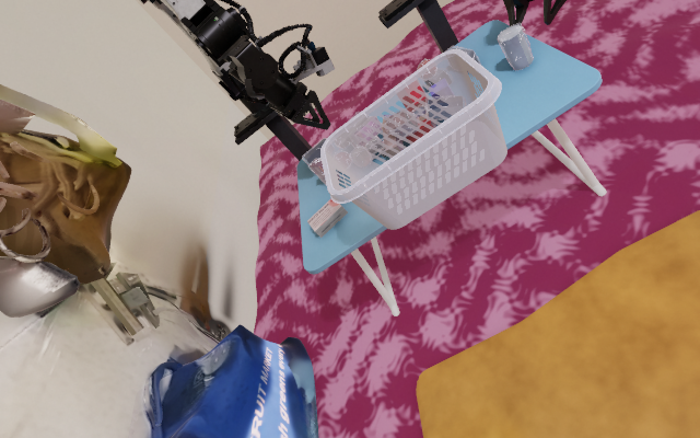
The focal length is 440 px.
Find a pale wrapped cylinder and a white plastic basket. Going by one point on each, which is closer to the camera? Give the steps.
Pale wrapped cylinder: pixel (514, 54), depth ≈ 76.7 cm
White plastic basket: pixel (435, 172), depth ≈ 64.9 cm
Comparison: 64.9 < 76.7
Closer: white plastic basket
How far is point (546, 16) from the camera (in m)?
0.761
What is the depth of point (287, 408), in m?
0.858
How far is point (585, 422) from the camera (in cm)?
59.7
